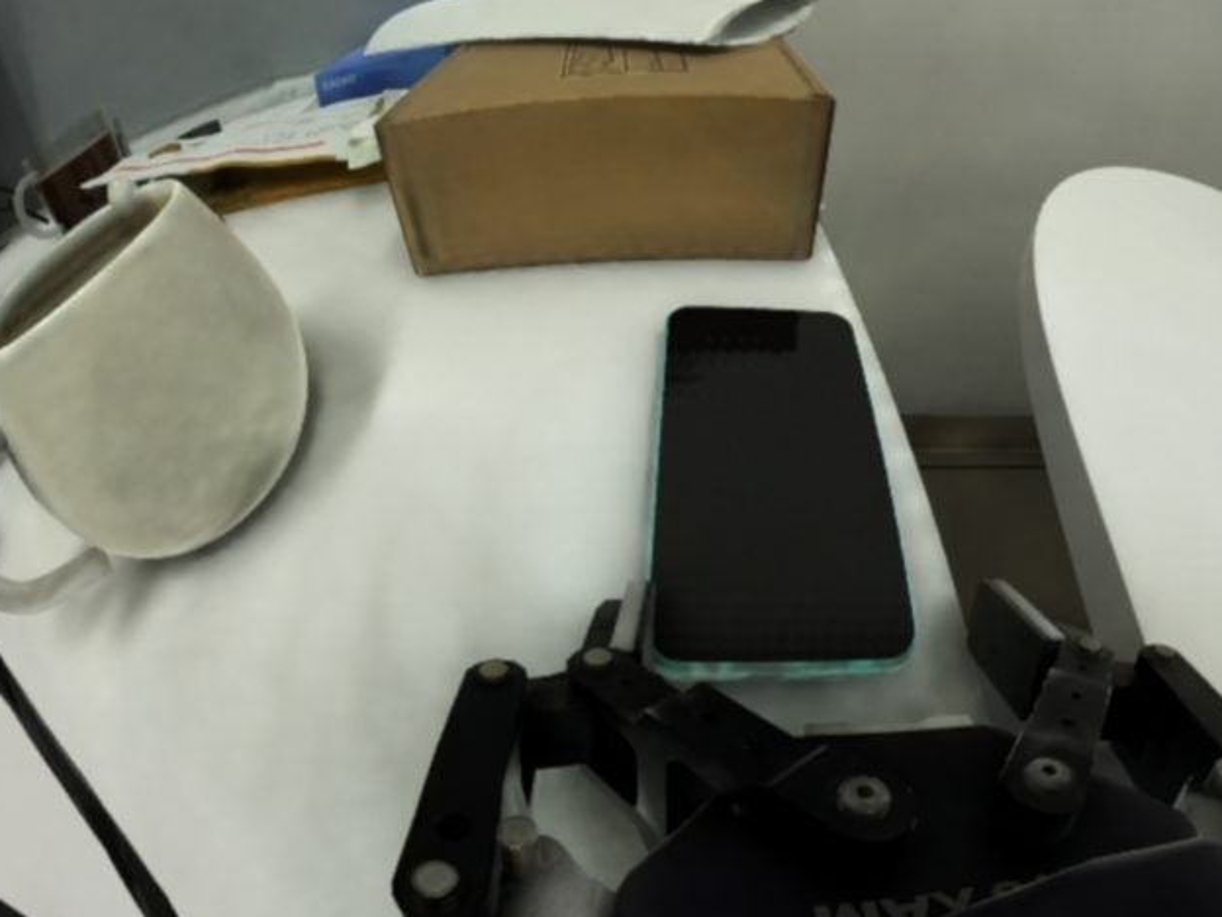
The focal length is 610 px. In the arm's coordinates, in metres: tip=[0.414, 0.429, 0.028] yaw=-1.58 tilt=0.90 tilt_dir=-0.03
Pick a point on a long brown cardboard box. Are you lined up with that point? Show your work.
Long brown cardboard box: at (561, 157)
Going straight down, the gripper lands at: (796, 630)
Offset right in the picture ≈ -0.088 m
Offset up in the picture ≈ 0.155 m
Picture right, in the arm's axes = (cos(yaw), sin(yaw)) = (cos(-1.58), sin(-1.58)) = (-0.009, -1.000)
Picture up, in the arm's axes = (-sin(yaw), cos(yaw)) = (1.000, -0.009)
Move = offset right × picture right + offset up × picture up = -0.088 × (-0.009, -1.000) + 0.155 × (1.000, -0.009) = (0.156, 0.087) m
Target = tip + move = (0.414, 0.429) + (0.156, 0.087) = (0.570, 0.516) m
Length of the move = √(0.156² + 0.087²) = 0.179 m
Lined up (within 0.02 m)? 0.179 ≥ 0.02, so no
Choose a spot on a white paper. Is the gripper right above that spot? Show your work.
White paper: at (502, 18)
Going straight down, the gripper lands at: (796, 630)
Offset right in the picture ≈ -0.146 m
Offset up in the picture ≈ 0.292 m
Picture right, in the arm's axes = (cos(yaw), sin(yaw)) = (cos(-1.58), sin(-1.58)) = (-0.009, -1.000)
Picture up, in the arm's axes = (-sin(yaw), cos(yaw)) = (1.000, -0.009)
Move = offset right × picture right + offset up × picture up = -0.146 × (-0.009, -1.000) + 0.292 × (1.000, -0.009) = (0.293, 0.143) m
Target = tip + move = (0.414, 0.429) + (0.293, 0.143) = (0.707, 0.572) m
Length of the move = √(0.293² + 0.143²) = 0.326 m
Lined up (within 0.02 m)? 0.326 ≥ 0.02, so no
